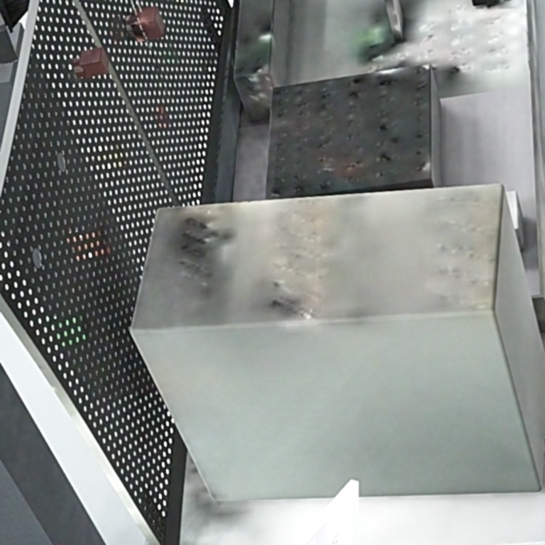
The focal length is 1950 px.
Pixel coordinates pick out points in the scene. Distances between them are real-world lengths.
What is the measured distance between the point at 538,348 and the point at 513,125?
1.531 feet

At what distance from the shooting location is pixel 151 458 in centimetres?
243.6

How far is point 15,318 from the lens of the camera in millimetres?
2052

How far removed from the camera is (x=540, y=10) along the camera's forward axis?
291.1 centimetres

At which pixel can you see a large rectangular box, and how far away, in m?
(333, 375), 2.234 m

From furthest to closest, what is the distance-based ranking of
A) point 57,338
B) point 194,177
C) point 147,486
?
point 194,177 → point 147,486 → point 57,338

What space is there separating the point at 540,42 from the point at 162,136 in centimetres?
59.9

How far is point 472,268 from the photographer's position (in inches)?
84.72

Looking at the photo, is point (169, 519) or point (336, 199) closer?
point (336, 199)

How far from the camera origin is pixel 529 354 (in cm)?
232.8

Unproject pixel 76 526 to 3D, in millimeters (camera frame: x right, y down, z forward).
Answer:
(-318, 411, 3161)

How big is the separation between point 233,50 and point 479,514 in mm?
900

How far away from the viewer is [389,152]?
2.676m

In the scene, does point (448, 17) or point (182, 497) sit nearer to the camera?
point (182, 497)

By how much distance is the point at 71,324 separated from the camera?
2.223 metres

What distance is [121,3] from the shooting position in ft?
8.479

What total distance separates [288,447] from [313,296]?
25.6 cm

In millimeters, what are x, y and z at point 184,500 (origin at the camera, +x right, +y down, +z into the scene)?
(-112, 292, 2494)
